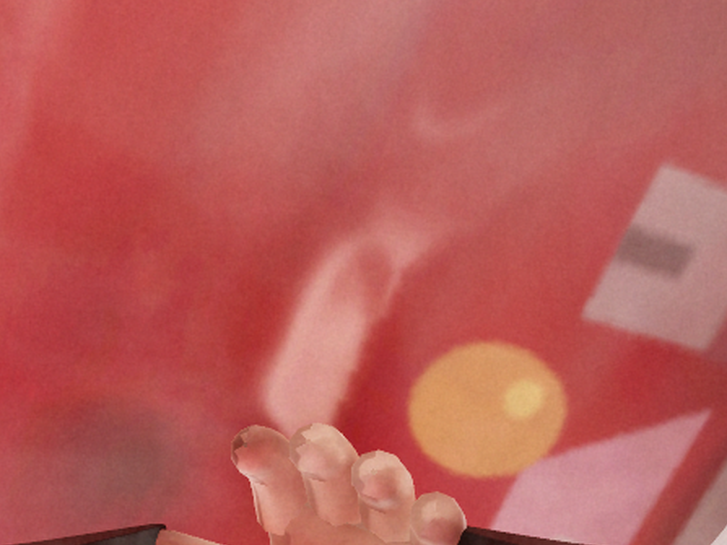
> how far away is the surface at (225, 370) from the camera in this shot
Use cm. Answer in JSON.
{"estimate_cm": 11.5}
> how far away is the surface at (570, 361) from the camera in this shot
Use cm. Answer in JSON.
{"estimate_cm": 11.9}
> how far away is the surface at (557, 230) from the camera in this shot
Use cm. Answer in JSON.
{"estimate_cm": 11.2}
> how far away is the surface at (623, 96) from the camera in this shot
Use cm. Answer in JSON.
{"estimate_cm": 10.6}
